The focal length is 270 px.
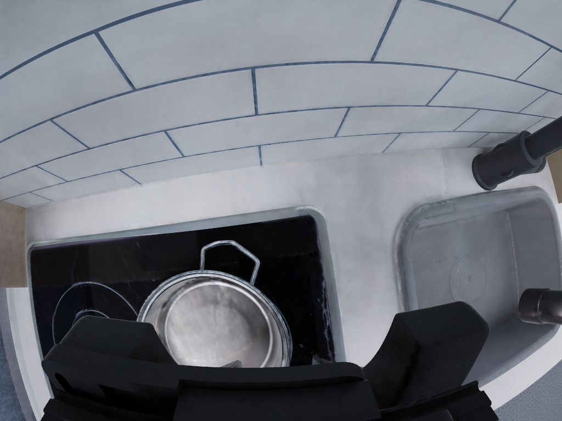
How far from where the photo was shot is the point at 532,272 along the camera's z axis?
0.234 metres

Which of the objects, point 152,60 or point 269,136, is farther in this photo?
point 269,136

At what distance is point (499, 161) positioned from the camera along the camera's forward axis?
177 mm

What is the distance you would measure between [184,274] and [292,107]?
0.113 metres

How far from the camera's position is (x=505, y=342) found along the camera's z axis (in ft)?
0.680

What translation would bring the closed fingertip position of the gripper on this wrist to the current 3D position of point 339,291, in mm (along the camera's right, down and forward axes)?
(45, -31, 47)

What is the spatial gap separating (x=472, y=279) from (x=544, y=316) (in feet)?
0.571

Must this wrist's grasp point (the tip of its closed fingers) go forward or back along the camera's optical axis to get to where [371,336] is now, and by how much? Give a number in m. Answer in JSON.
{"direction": "forward", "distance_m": 0.041}

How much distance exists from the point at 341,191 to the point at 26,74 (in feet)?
0.672

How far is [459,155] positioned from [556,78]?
0.126 meters

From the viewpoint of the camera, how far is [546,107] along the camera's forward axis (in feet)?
0.437

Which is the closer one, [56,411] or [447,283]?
[56,411]

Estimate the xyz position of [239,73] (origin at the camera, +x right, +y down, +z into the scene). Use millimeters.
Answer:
(-17, -55, 100)

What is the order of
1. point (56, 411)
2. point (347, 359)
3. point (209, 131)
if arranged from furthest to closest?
point (347, 359), point (209, 131), point (56, 411)

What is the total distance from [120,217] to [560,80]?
13.39 inches

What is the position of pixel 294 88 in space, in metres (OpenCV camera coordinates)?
(0.006, -0.056, 0.116)

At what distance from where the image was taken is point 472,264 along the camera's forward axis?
260mm

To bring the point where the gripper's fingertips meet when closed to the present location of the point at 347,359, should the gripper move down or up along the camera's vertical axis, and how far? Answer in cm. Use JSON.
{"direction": "down", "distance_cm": 2.1}

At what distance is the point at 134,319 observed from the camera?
0.575 ft

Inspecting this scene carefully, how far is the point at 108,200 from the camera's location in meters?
0.197

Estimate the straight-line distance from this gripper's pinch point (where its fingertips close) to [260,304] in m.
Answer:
0.047

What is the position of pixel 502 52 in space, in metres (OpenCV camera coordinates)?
(0.107, -0.076, 0.085)

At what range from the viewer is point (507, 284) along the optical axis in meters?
0.255

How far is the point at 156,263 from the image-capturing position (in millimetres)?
184

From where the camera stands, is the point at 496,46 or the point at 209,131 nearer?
the point at 496,46

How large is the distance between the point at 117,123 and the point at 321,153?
5.57 inches

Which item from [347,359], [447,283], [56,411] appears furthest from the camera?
[447,283]
